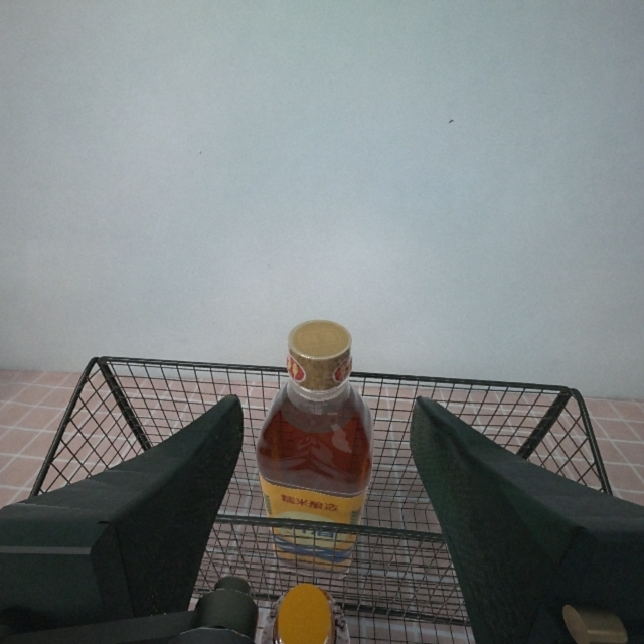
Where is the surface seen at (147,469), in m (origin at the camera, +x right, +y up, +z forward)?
(-0.039, -0.033, 0.065)

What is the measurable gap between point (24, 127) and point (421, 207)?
446 millimetres

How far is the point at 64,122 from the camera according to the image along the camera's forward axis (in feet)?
1.020

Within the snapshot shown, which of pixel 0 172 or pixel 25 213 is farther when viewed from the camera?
pixel 25 213

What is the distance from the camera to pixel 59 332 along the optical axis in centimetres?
47.8

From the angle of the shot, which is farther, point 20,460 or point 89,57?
point 20,460

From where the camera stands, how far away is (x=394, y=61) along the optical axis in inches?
10.74

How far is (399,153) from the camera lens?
1.033 ft

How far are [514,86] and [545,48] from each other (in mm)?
32

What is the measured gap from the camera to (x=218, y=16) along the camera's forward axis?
26.0cm

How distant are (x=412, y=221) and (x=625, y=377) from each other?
46.8cm

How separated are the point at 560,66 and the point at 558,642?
1.338ft

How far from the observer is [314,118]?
0.300m

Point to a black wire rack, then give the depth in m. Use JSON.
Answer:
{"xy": [126, 413], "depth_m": 0.256}

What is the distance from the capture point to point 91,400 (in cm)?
48.2

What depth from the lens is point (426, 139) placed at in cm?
30.7

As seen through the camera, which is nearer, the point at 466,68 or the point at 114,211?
the point at 466,68

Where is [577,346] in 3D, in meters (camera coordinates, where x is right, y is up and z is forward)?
(0.396, -0.038, 0.452)
